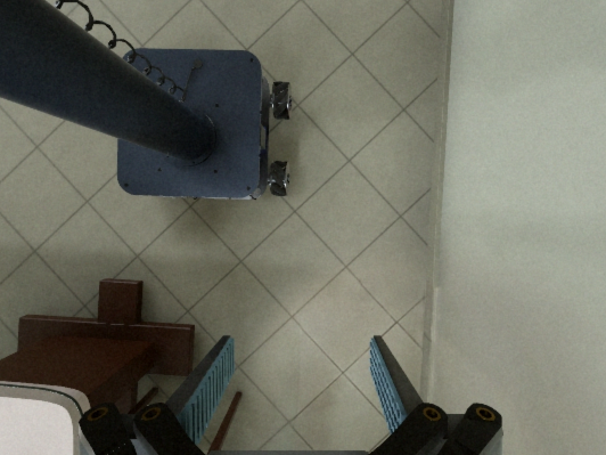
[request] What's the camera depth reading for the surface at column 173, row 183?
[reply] 87.7 centimeters.
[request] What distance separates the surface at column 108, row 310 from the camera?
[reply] 118.4 centimeters.
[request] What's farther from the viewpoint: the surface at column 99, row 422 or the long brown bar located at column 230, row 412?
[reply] The long brown bar located at column 230, row 412.
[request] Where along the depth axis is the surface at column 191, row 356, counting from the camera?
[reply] 119.8 centimeters.
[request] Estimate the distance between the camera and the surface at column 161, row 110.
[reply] 58.6 centimeters.
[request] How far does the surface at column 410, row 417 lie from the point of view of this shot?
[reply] 9.9 centimeters.
